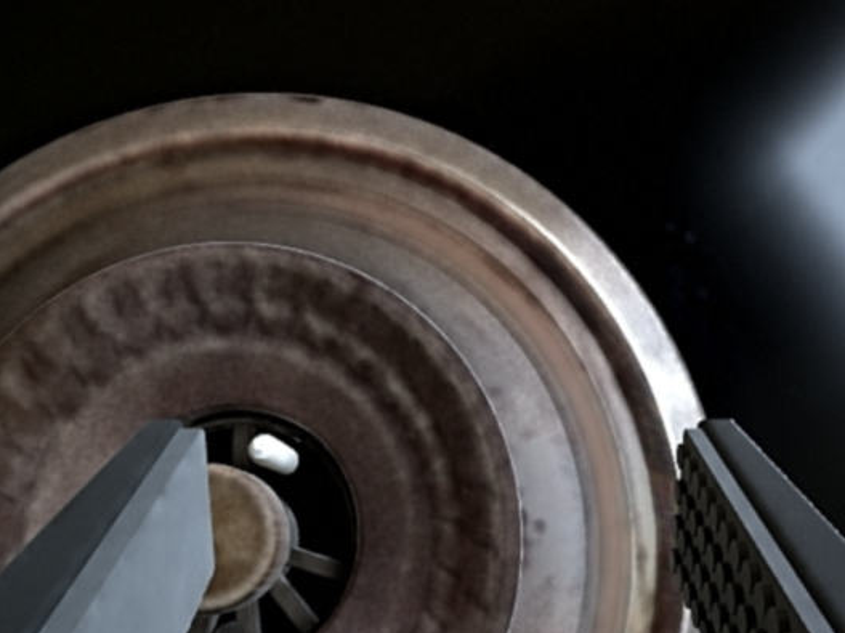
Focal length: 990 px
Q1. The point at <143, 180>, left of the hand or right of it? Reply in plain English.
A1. With the gripper as reference, the point at <143, 180> sits to the left.

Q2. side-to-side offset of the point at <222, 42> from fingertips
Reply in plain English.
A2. The arm's lateral step to align the jaws with the point at <222, 42> is 5.6 cm to the left.

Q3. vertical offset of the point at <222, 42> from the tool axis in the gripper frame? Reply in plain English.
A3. The up/down move of the end effector in its own frame that lines it up with the point at <222, 42> is 5.6 cm up.

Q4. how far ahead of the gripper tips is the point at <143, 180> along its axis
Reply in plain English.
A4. In the pointing direction, the distance still to close between the jaws and the point at <143, 180> is 11.4 cm.

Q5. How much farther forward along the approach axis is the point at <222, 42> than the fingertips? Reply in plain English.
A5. The approach-axis offset between the TCP and the point at <222, 42> is 13.7 cm.

